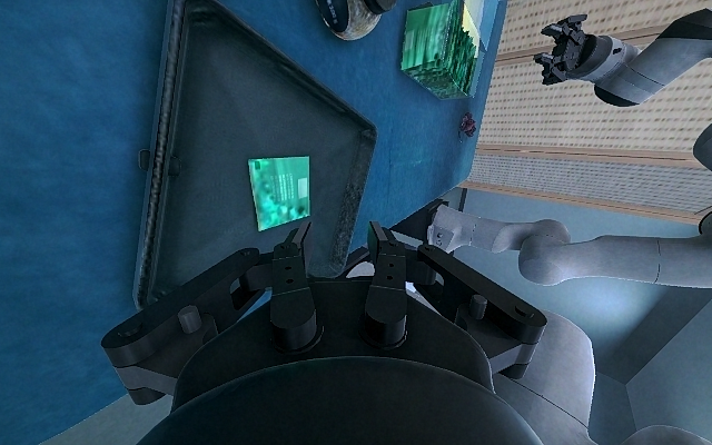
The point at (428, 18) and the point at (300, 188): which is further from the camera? the point at (428, 18)
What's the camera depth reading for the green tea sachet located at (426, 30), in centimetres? 36.7 cm
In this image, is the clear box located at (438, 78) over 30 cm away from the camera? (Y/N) Y
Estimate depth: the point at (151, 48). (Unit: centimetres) 16.9 cm
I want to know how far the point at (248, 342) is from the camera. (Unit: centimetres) 5.9 cm
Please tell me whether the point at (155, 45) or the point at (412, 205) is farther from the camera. the point at (412, 205)
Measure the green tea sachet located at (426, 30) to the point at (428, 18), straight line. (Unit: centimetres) 1.8 cm
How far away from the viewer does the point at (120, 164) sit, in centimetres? 17.3 cm
